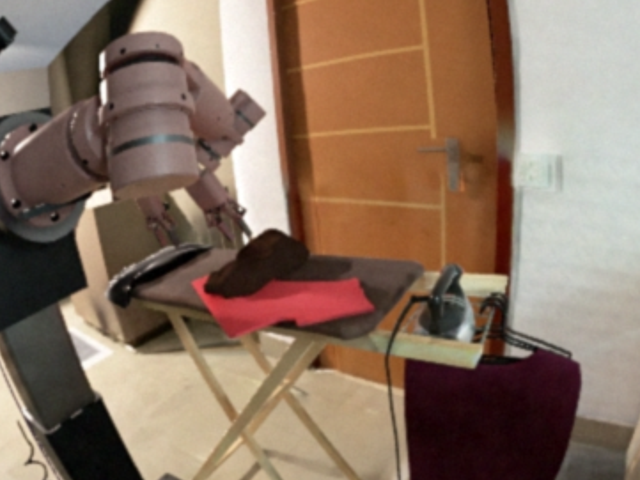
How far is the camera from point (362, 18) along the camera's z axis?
154.4 centimetres

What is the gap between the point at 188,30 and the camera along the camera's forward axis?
7.269ft

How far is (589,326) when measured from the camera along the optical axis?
1.272 meters

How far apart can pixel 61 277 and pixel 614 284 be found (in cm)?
152.0

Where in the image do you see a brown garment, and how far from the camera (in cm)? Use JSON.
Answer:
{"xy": [282, 259], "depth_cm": 105.2}

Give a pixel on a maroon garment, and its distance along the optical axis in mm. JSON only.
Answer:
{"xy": [493, 438], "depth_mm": 920}

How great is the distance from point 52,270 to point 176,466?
4.716 feet

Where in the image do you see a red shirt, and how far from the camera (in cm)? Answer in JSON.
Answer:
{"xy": [332, 296], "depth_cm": 87.6}

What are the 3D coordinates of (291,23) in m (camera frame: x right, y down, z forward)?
(-0.147, -0.982, 1.754)

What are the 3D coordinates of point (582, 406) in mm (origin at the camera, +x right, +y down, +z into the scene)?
(1029, 657, 1350)

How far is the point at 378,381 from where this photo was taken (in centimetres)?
204.7

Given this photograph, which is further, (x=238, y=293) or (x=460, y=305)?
(x=238, y=293)

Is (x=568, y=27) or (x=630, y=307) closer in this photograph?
(x=568, y=27)

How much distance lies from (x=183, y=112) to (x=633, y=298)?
1451mm

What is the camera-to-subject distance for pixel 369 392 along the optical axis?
1.993m

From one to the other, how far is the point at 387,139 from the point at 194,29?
55.42 inches

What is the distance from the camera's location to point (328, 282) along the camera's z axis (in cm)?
95.4

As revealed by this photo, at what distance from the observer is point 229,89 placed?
2040 millimetres

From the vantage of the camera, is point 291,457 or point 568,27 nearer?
point 568,27

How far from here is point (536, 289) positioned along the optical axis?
1374 millimetres
